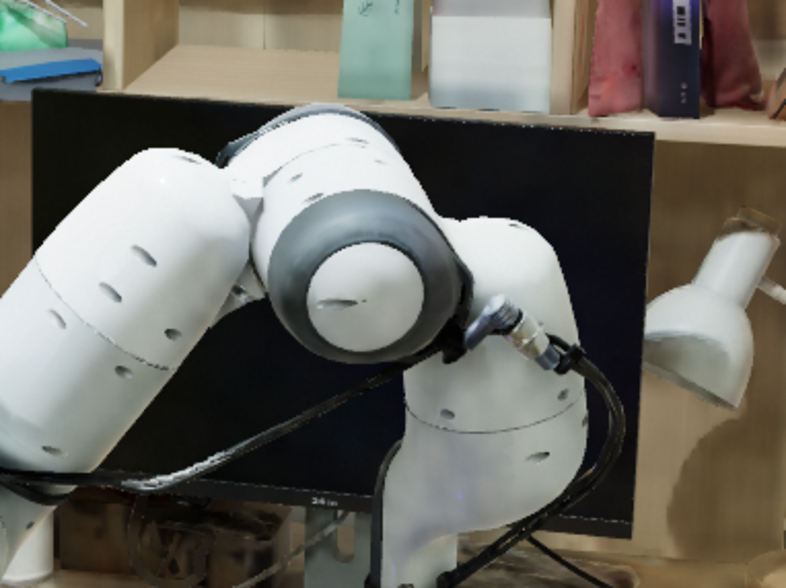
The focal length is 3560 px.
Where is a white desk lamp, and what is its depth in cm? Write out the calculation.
Position in the image: (719, 346)
Edge pixels: (678, 386), (758, 211)
Size in pixels = sqrt((758 - 678)^2 + (386 - 211)^2) = 192 px
Actual size ≈ 18.2 cm
Depth = focal length * actual size / size in pixels = 3560 * 18.2 / 192 = 337.5 cm
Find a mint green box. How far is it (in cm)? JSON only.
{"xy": [371, 54], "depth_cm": 311.9}
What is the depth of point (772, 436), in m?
3.36
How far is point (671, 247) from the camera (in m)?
3.32
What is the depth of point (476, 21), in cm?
307.0
